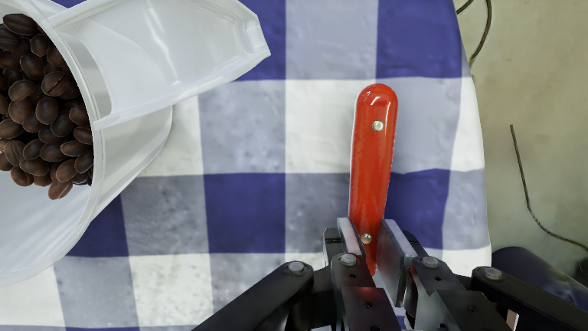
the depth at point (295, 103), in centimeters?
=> It's 16.7 cm away.
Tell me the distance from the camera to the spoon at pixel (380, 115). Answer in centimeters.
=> It's 14.4 cm away.
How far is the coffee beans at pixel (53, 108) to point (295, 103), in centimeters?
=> Straight line: 9.6 cm.
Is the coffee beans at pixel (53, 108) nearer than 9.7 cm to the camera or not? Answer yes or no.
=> no
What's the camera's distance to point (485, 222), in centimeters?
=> 18.5 cm, roughly.
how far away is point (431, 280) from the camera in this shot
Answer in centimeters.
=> Depth: 11.2 cm.
